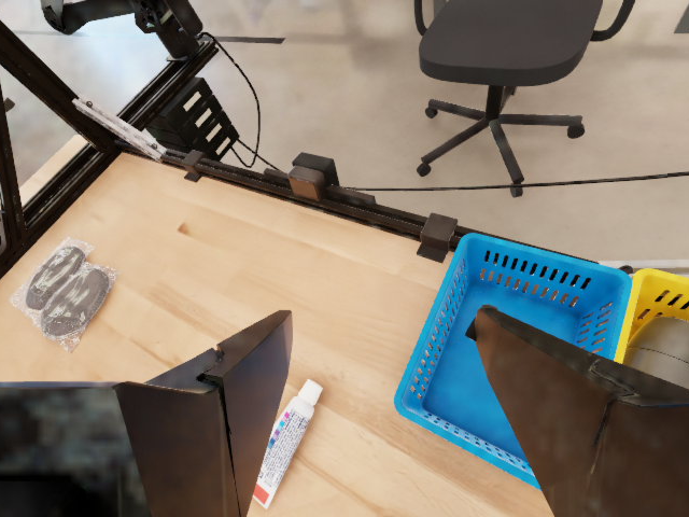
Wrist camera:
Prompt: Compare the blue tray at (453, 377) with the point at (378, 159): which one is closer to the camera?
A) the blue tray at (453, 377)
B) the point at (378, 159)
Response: A

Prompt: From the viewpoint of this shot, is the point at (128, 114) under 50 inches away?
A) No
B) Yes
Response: B

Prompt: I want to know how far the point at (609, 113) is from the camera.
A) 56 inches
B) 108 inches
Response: A

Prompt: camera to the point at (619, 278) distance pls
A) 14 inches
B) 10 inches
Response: B

